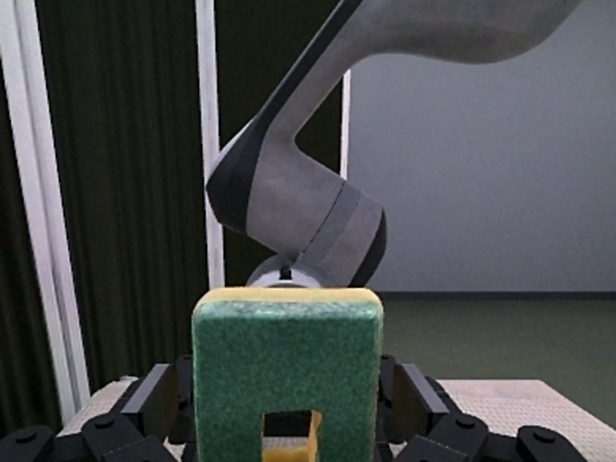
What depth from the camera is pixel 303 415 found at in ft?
0.69

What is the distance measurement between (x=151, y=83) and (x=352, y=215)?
2.469ft

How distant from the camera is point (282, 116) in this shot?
34.0cm

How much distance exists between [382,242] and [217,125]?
3.105 ft

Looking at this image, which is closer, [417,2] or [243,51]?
[417,2]

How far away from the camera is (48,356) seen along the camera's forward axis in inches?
24.26

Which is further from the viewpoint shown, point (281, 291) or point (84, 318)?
point (84, 318)

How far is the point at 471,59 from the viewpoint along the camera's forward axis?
12.73 inches

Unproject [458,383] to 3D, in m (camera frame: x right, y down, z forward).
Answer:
(0.238, 0.248, 0.616)

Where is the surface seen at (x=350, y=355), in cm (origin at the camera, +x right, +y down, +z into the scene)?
(1.4, 4.3, 13.1)

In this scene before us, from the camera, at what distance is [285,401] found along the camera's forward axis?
13.1 cm

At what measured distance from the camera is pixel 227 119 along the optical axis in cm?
122.5

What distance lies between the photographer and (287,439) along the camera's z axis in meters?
0.46

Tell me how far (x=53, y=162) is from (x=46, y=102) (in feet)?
0.29

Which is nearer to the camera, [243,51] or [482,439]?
[482,439]

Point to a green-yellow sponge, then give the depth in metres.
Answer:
(230, 333), 0.127 metres

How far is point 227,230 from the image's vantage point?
1251mm

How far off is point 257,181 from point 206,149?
905 mm
